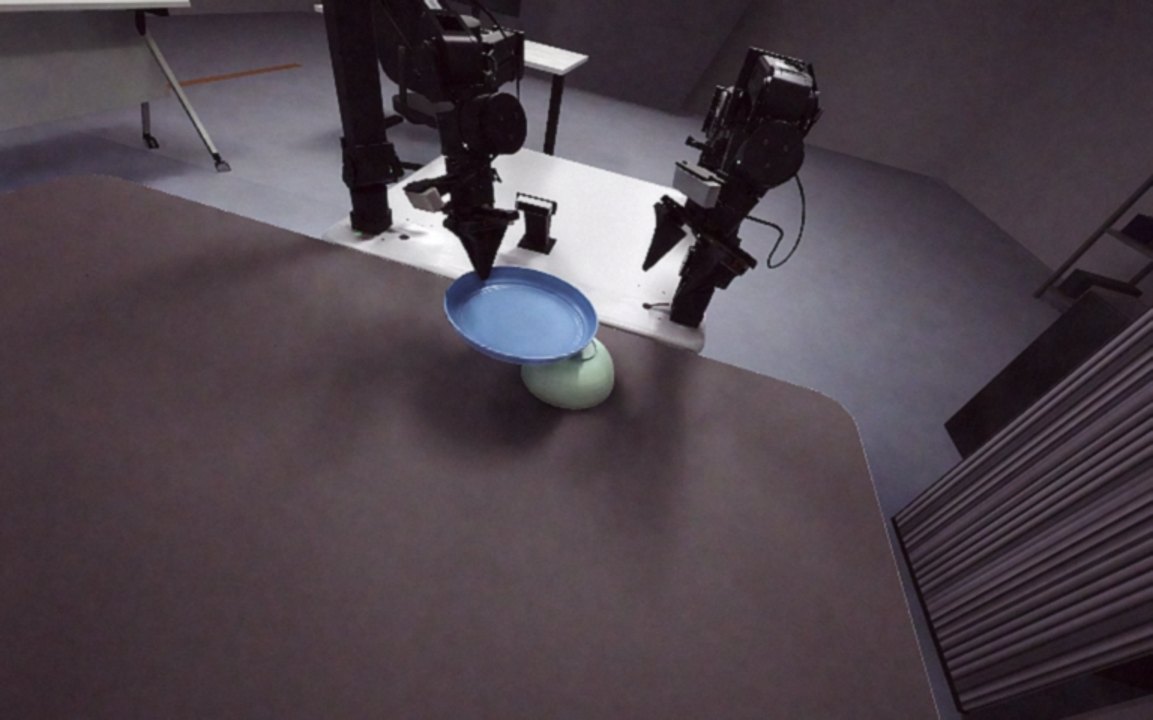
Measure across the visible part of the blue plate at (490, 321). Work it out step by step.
True span ≈ 19.7 cm
Opposite edges: (444, 296), (595, 334)
Span in the image = √((595 - 444)² + (334 - 296)²) = 156 px
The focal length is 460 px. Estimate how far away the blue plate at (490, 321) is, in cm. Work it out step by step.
Distance from the camera = focal length × true span / span in the image = 460 × 19.7 / 156 = 58.1 cm
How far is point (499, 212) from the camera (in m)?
0.544
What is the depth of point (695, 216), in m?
0.567
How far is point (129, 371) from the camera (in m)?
0.528
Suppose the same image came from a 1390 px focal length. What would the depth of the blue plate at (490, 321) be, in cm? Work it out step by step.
Distance from the camera = focal length × true span / span in the image = 1390 × 19.7 / 156 = 175.5 cm
